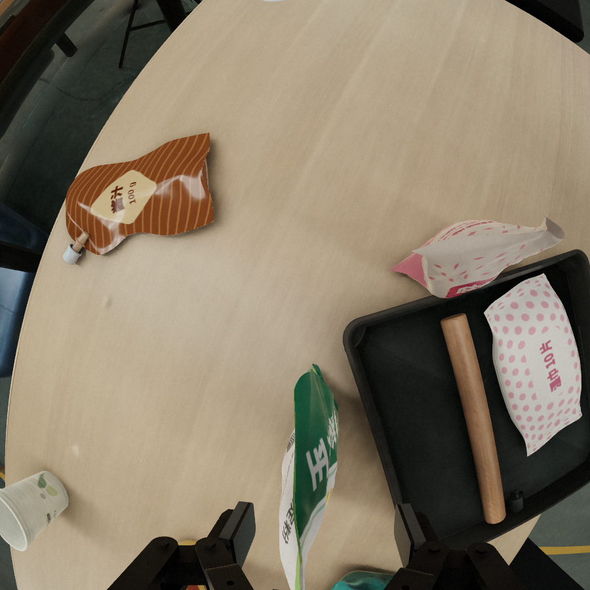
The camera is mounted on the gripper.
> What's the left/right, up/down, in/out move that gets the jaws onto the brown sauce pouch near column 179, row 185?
14.1 cm to the left; 22.7 cm up; 11.7 cm forward.
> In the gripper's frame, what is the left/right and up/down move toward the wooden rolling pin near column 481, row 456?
14.9 cm to the right; 3.4 cm down.
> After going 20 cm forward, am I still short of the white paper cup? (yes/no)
No.
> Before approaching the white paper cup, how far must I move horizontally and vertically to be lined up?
33.1 cm to the left; 11.0 cm down.
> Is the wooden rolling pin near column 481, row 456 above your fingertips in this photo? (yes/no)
Yes.
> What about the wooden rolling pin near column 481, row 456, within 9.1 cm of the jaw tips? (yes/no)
No.
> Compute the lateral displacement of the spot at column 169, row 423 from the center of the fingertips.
16.0 cm to the left.
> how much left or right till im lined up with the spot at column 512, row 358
17.7 cm to the right.
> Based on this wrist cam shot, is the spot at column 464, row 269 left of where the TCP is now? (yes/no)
No.
